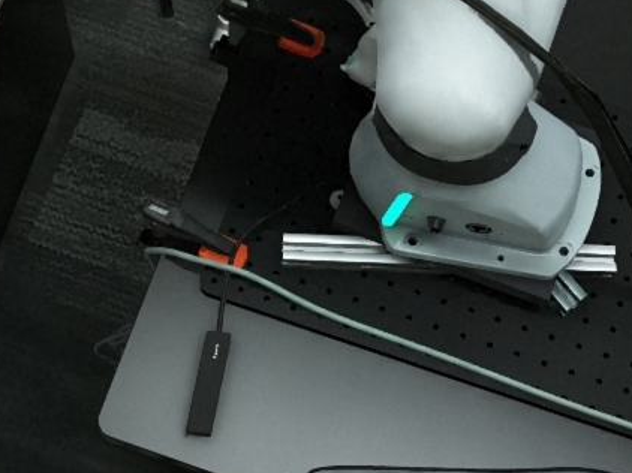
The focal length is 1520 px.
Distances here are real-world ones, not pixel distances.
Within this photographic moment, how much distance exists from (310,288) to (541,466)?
258mm

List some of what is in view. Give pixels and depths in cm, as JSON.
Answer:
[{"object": "black hub", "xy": [201, 428], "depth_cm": 132.7}]

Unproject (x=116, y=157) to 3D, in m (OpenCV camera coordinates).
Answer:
(-0.313, -0.123, 2.373)

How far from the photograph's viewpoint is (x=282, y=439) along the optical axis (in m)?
1.345

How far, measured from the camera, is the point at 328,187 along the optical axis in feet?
4.631

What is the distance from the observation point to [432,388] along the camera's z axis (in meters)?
1.368

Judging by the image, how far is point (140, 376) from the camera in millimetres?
1355

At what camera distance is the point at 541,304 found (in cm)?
136.3

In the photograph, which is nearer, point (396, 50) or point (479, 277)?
point (396, 50)

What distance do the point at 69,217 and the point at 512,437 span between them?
1145 millimetres

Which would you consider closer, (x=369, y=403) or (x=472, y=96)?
(x=472, y=96)

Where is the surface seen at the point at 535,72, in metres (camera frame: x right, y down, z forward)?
(0.147, -0.110, 1.023)

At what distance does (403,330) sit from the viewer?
137.1 centimetres

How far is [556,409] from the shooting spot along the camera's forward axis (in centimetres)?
135.6

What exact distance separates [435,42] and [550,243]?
1.298 feet

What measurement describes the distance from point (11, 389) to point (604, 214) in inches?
44.28

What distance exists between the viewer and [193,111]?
2405 millimetres
